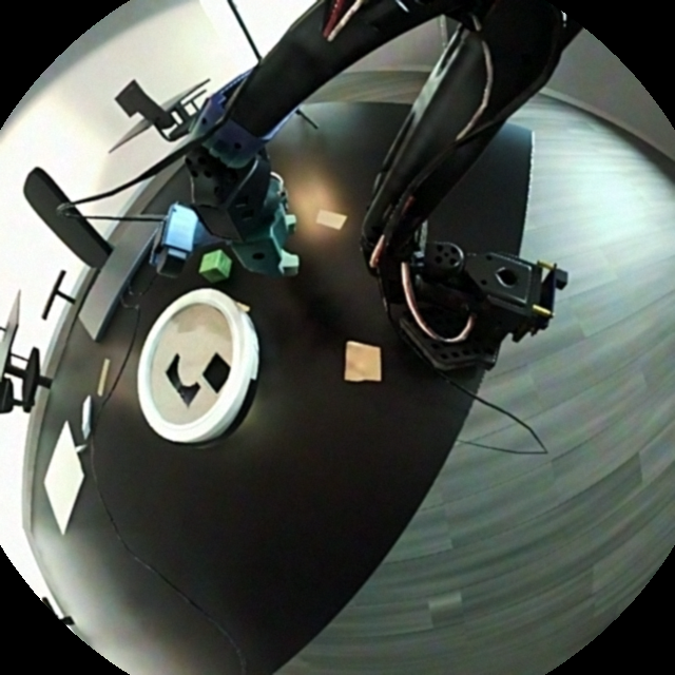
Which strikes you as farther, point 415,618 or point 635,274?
point 635,274

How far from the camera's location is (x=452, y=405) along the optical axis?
21.7 cm

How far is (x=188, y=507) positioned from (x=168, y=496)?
3.7 centimetres

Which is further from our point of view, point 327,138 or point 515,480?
point 515,480

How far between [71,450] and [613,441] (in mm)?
1668

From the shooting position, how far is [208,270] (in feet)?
1.03

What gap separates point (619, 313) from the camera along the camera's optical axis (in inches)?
30.09

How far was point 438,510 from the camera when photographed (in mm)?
764

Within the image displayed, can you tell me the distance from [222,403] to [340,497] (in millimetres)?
140

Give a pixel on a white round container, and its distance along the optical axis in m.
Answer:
(197, 401), 0.261 m

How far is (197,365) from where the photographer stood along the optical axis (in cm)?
27.5

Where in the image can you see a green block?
[213, 270]

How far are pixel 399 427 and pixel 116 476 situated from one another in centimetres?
41.7

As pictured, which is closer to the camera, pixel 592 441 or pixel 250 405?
pixel 250 405

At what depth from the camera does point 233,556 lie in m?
0.21

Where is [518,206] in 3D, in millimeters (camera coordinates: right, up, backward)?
(229, 166, -265)

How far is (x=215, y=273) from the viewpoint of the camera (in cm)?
32.2

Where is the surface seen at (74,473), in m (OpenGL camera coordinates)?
(-0.518, -0.267, -0.309)

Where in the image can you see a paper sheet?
(66, 470)

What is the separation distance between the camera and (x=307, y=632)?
0.16 m
